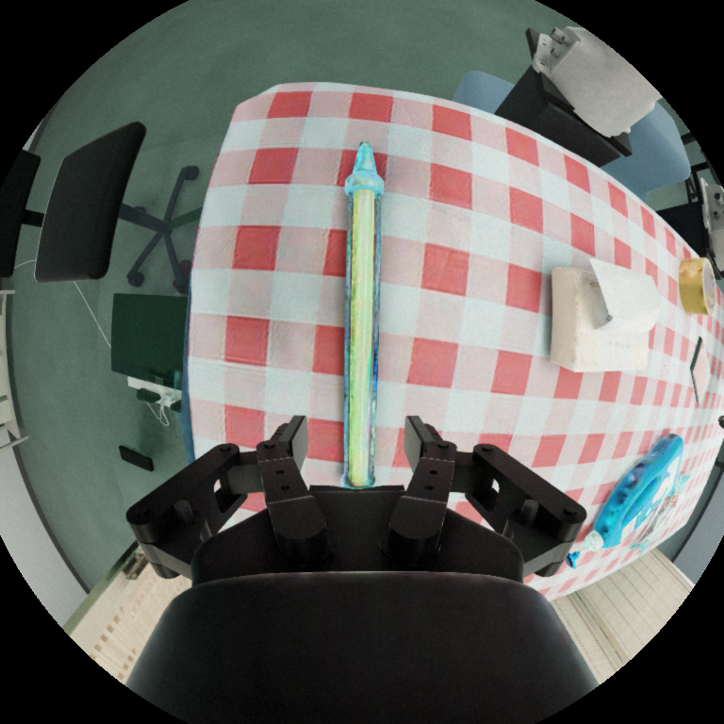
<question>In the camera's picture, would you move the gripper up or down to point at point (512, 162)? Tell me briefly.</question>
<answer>Needs to go up.</answer>
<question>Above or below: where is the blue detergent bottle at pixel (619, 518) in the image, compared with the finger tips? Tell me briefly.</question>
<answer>In the image, the blue detergent bottle at pixel (619, 518) is below the finger tips.</answer>
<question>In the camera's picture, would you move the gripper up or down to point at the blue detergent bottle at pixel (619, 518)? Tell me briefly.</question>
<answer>Needs to go down.</answer>
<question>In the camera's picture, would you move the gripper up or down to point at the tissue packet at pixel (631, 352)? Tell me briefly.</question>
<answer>Needs to go up.</answer>
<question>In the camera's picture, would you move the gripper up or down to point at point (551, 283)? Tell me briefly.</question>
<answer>Needs to go up.</answer>
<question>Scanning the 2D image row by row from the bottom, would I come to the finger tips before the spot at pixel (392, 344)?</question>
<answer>Yes.</answer>
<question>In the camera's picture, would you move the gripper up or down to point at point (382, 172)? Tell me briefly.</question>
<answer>Needs to go up.</answer>
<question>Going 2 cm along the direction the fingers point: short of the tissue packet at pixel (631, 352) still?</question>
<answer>Yes</answer>
